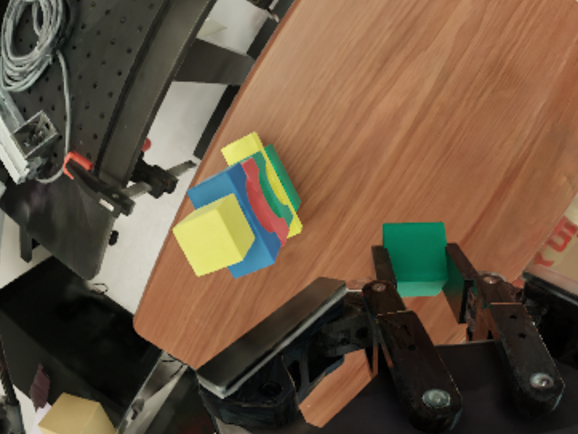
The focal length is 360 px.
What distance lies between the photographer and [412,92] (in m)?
0.29

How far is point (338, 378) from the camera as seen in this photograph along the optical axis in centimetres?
40.2

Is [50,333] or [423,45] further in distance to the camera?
[50,333]

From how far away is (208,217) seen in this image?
17.3 centimetres

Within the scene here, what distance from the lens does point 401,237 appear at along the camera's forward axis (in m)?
0.16

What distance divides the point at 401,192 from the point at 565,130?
0.18m

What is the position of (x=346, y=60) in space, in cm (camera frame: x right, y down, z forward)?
(4.8, -13.5, 28.9)

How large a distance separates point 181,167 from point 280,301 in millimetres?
277

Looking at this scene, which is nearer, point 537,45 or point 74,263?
point 537,45

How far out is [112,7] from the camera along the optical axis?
31.2cm

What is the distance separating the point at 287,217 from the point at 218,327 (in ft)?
0.64

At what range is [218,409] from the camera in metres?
0.08

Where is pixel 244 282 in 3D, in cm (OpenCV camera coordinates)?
(-4.7, 6.8, 37.4)

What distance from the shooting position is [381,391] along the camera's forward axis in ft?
0.25

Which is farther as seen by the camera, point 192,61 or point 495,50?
point 192,61

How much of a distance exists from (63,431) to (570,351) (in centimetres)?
131.1

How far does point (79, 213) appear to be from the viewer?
1.353 ft
